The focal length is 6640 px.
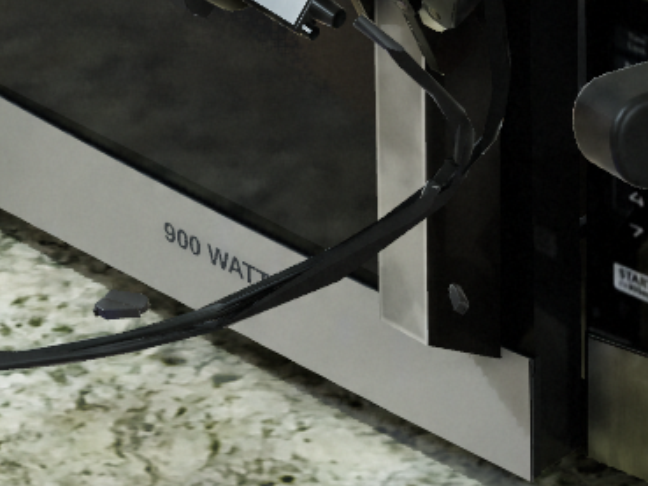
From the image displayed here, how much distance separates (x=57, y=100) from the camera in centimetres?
245.0

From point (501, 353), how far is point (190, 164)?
15.3 cm

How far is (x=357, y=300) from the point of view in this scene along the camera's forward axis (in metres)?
2.368

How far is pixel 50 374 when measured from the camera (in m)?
2.460

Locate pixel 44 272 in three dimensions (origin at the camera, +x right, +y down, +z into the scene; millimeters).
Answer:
(-106, 11, 2519)

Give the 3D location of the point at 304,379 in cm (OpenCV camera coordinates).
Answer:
(-0.7, 5.1, 245.3)

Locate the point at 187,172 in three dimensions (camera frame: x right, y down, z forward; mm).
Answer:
(-50, -26, 2411)

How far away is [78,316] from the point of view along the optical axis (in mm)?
2493

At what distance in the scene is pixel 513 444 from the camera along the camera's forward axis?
2.341 m

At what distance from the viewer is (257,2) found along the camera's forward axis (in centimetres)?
204.5

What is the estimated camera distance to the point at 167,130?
7.901ft

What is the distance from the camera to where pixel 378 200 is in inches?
89.66

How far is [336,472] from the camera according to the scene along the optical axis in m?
2.402
